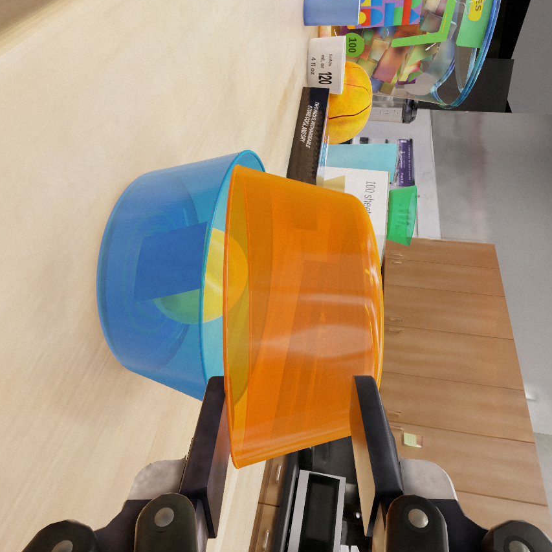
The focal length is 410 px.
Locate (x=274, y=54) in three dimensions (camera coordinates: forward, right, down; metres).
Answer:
(0.422, -0.001, -0.225)

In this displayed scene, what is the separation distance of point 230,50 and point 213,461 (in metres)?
0.279

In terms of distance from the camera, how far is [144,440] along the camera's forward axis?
8.49 inches

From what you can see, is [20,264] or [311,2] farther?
[311,2]

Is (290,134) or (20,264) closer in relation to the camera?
(20,264)

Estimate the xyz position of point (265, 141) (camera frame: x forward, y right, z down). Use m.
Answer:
(0.420, -0.010, -0.137)

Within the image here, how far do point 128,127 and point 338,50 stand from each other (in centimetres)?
54.6

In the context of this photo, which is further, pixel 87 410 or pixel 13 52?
pixel 87 410

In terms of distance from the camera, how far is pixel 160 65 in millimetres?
198

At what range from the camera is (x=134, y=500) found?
0.094 metres

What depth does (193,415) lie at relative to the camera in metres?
0.285

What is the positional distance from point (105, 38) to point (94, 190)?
0.184 ft

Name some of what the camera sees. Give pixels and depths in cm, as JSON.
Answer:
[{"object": "black box", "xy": [310, 103], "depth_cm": 60.4}, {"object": "blue cylinder", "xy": [331, 6], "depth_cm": 55.8}, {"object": "orange bowl", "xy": [294, 375], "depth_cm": 12.0}, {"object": "white cylinder", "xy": [324, 63], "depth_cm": 62.8}]

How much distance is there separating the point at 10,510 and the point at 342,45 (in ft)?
2.197

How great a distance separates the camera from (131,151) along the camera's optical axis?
18.0 centimetres

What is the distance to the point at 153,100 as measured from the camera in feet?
0.635

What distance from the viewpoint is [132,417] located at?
201 mm

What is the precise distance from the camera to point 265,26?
38.0cm
